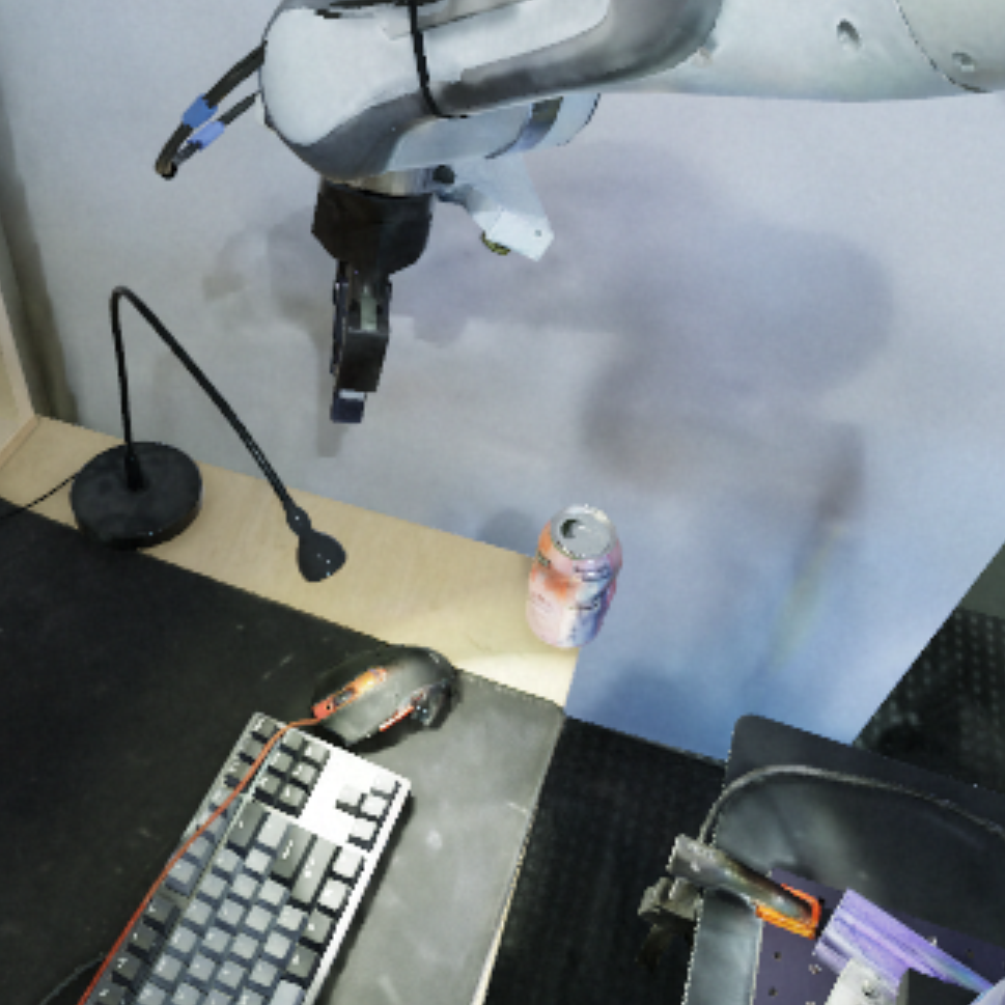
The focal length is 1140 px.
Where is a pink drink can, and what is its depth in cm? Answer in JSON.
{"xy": [555, 592], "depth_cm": 93.2}
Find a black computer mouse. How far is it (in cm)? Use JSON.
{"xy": [427, 686], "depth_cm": 90.2}
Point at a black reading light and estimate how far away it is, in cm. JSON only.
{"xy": [163, 499], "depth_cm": 105.3}
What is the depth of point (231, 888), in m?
0.781
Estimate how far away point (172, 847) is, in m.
0.833
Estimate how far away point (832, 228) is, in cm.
112.9
